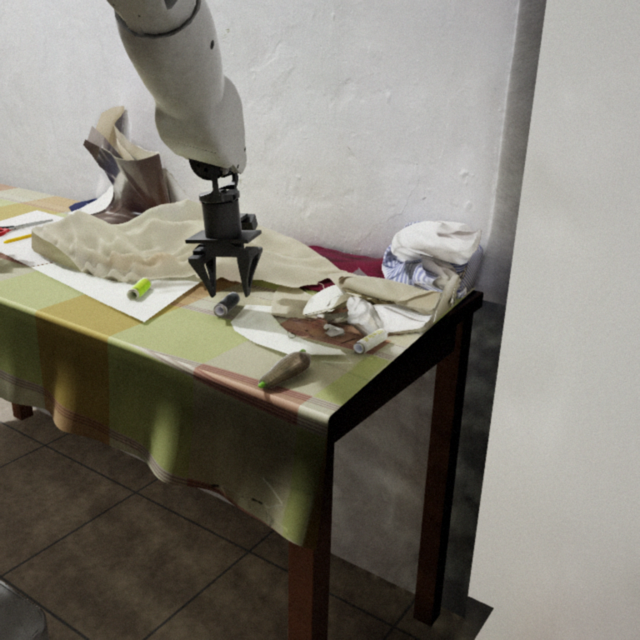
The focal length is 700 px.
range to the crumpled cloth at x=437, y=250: 1.15 metres
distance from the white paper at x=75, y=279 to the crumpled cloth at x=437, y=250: 0.64 metres
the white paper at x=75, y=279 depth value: 1.26 metres
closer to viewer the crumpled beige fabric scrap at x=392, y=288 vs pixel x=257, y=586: the crumpled beige fabric scrap at x=392, y=288
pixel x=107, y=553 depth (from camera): 1.68 metres
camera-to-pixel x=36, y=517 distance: 1.80 metres
